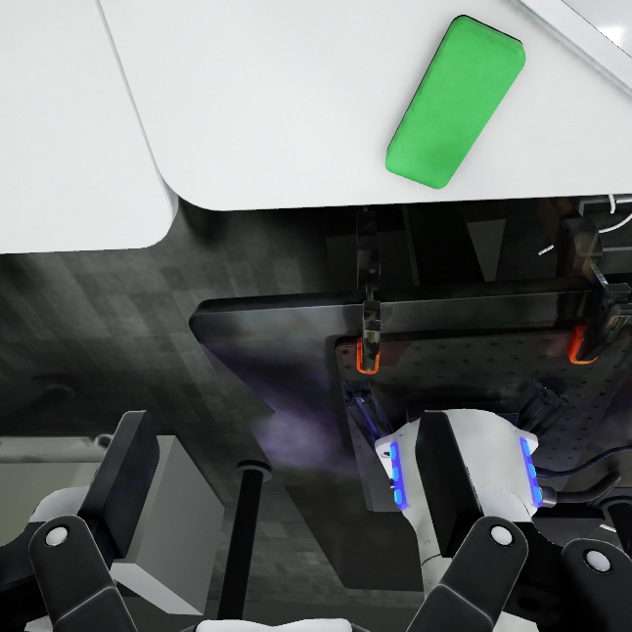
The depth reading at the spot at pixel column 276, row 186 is 401 mm.
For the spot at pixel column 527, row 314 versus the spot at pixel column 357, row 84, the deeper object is the spot at pixel column 527, row 314.
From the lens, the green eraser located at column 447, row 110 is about 332 mm away.
